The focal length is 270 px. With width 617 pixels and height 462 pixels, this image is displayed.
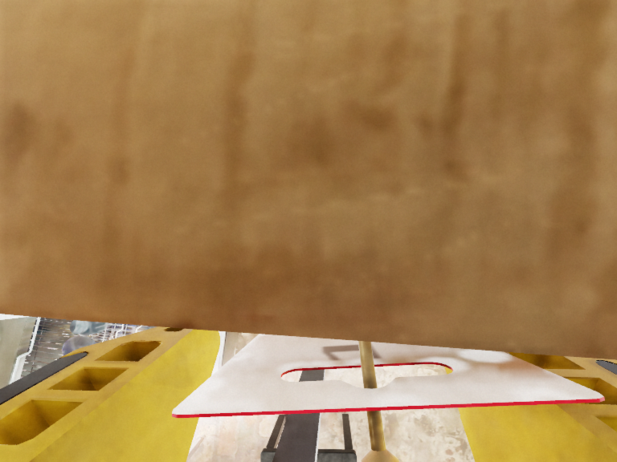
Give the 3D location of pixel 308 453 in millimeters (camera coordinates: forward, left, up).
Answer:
(288, 0, -235)

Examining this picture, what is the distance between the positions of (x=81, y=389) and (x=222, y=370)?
0.04m

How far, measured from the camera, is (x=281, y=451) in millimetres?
288

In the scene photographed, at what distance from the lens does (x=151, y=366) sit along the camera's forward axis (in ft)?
0.21

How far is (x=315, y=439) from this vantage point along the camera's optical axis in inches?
12.28

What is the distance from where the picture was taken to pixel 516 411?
0.188 ft

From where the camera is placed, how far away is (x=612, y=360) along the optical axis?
6.1 cm

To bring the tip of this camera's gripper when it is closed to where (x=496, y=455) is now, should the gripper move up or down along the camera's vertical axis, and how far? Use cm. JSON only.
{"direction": "down", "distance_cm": 1.9}

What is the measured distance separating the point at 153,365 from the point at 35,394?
20 millimetres

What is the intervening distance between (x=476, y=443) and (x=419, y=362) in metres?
0.05

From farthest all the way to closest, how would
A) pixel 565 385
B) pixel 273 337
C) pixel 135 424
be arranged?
pixel 273 337
pixel 135 424
pixel 565 385

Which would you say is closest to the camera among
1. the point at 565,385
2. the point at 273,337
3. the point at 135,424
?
the point at 565,385

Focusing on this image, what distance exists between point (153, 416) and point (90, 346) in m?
0.03

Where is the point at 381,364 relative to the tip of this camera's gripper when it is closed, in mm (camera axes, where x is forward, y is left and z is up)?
(-46, -7, 10)

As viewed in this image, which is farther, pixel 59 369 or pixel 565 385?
pixel 59 369

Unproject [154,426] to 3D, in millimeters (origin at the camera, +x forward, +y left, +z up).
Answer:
(65, 37, -47)

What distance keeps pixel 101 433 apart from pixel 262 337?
0.04 meters

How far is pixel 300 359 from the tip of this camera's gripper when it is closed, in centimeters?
4.2

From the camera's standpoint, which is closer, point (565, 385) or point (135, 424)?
point (565, 385)

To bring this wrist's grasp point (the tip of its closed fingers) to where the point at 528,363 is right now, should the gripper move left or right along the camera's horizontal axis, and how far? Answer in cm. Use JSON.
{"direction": "right", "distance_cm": 3.0}

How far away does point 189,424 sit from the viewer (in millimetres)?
80

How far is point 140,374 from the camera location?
6.1 cm

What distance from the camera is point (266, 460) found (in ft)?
3.91

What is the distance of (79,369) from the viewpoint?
0.06 m

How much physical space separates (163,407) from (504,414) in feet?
0.27

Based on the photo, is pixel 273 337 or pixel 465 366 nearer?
pixel 465 366

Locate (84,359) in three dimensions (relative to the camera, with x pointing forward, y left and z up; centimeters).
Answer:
(6.6, 5.4, -3.1)
